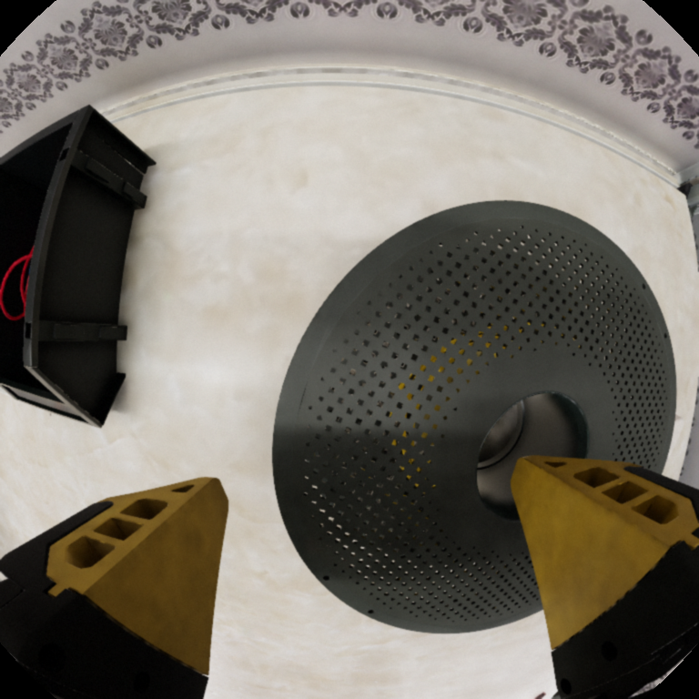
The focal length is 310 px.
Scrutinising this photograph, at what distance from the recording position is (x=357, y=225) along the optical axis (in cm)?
16.7

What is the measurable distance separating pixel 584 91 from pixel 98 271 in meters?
0.386

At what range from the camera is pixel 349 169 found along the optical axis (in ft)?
0.544

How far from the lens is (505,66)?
0.152 m

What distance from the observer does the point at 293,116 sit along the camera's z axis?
0.165 meters

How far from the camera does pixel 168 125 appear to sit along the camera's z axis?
0.167 metres

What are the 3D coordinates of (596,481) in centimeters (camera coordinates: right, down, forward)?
(6.9, 3.7, 6.4)

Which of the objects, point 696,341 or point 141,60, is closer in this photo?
point 141,60

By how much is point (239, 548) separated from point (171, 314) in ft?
0.522

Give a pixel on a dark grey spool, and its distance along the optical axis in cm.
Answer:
(577, 379), 10.0 cm

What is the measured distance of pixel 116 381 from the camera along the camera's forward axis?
6.54 inches

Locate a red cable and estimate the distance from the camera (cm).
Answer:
[22, 278], 13.5 cm

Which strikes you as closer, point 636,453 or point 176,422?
point 636,453

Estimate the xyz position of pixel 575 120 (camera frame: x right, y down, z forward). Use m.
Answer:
(0.210, -0.212, 0.182)

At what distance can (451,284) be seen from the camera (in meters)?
0.100

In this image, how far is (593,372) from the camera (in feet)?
0.326

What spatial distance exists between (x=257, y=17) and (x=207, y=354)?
24.2 centimetres

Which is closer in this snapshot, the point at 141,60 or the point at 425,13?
the point at 425,13

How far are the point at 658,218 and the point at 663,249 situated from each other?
2.9 cm
